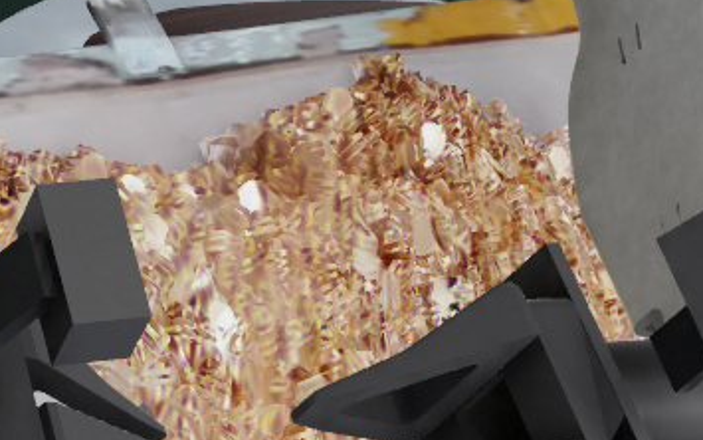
Prompt: How much distance separates the camera from the spot at column 430, row 379? No need to be exact.
Response: about 5 ft

Prompt: Give me the depth of the spot at column 115, row 6. No need to be exact.
Response: about 6 ft

Prompt: I need to know which is nearer the camera, the spot at column 88, row 308 or the spot at column 202, row 175.
Response: the spot at column 88, row 308

Prompt: What's the 3D distance the spot at column 88, row 308 to the spot at column 264, row 361? No need to be exact.
Response: about 1 ft

Prompt: Is the grey forked strip at column 111, row 16 out past 4.2 ft from the camera? Write 1 for yes and 0 for no.
Response: 1

Prompt: How far off is the spot at column 264, row 361 from whoever took this picture? No need to be exact.
Response: about 5 ft

